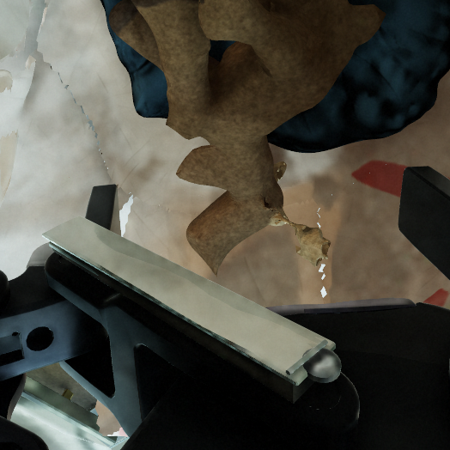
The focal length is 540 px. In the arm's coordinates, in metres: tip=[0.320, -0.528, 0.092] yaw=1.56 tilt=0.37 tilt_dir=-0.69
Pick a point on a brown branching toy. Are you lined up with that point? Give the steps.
Brown branching toy: pixel (279, 29)
Spot straight below the gripper: (262, 44)
Error right in the image ~ 0.007 m
Error up in the image ~ 0.005 m
Image right, in the arm's axes = (cos(yaw), sin(yaw)) = (cos(1.56), sin(1.56)) = (0.011, 1.000)
Image up, in the arm's axes = (-sin(yaw), cos(yaw)) = (-1.000, 0.011)
Move = error right * image right + error up * image up = 0.007 * (0.011, 1.000) + 0.005 * (-1.000, 0.011) = (-0.005, 0.007) m
Target = tip + move = (0.320, -0.528) + (-0.005, 0.007) = (0.315, -0.521) m
Length of the move = sqrt((-0.005)**2 + 0.007**2) = 0.009 m
Lined up (within 0.02 m)? 0.009 < 0.02, so yes
